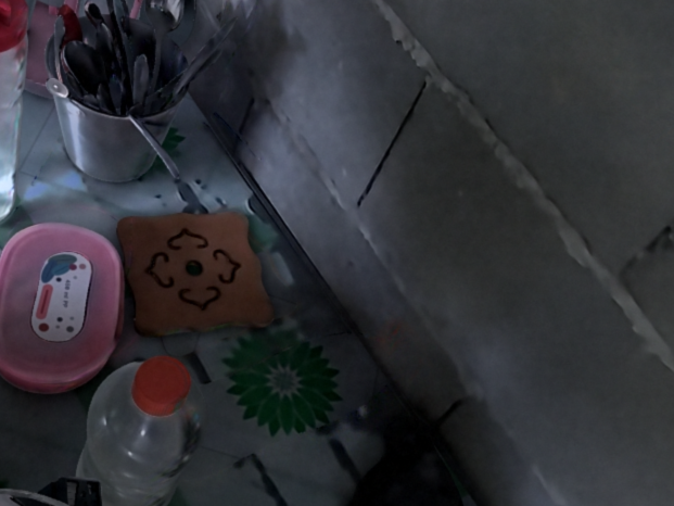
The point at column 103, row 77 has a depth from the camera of 33 in.
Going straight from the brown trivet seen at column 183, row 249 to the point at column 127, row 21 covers 10 in.
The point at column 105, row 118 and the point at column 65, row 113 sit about 2 in from each other.
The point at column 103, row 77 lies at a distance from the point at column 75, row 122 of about 3 in.
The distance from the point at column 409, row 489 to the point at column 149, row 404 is 13 in.
